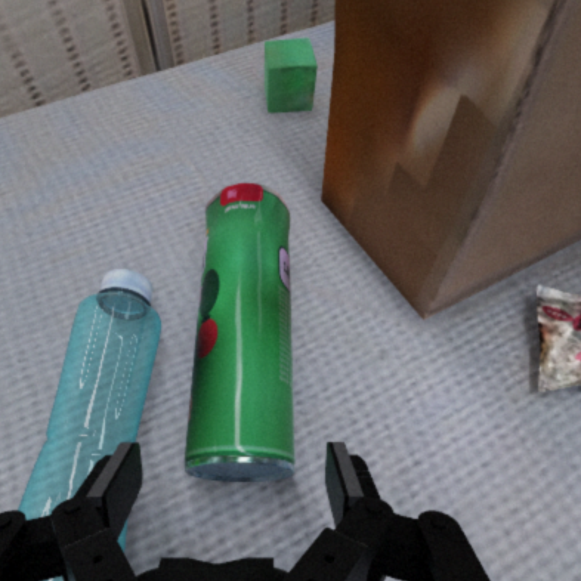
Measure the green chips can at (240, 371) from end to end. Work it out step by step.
Physical size: about 21.3 cm
Opposite edges: (240, 183), (240, 481)
Apparent size = 481 - 183 = 298 px
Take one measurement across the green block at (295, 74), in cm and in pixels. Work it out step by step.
Physical size: about 5.4 cm
Opposite edges: (264, 74), (316, 74)
Apparent size = 316 - 264 = 52 px
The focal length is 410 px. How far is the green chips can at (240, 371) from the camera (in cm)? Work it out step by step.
Depth = focal length * physical size / apparent size = 410 * 21.3 / 298 = 29.3 cm
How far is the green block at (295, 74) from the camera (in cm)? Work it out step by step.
Depth = focal length * physical size / apparent size = 410 * 5.4 / 52 = 42.6 cm
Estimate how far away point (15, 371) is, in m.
0.315
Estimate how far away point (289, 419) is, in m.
0.246
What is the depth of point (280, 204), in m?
0.318
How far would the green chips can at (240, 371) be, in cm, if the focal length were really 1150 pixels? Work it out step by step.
Depth = focal length * physical size / apparent size = 1150 * 21.3 / 298 = 82.2 cm
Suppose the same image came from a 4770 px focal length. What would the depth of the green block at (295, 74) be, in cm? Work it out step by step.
Depth = focal length * physical size / apparent size = 4770 * 5.4 / 52 = 495.3 cm
